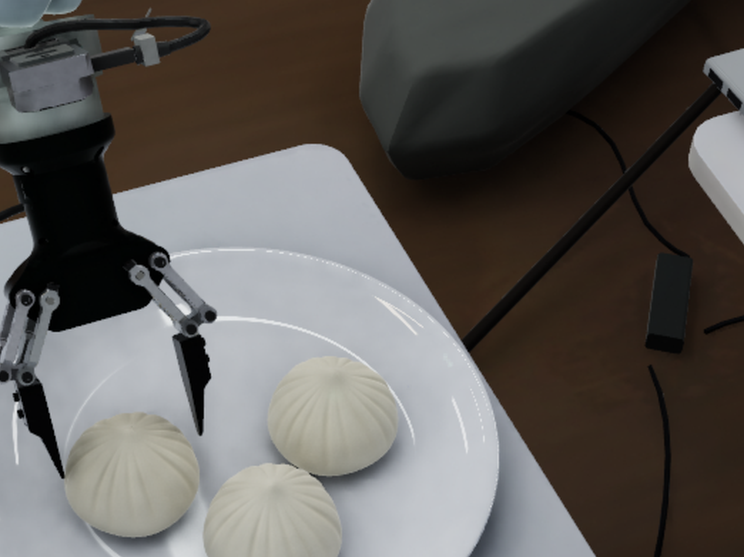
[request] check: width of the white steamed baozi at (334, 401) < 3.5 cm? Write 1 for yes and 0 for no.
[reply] 0
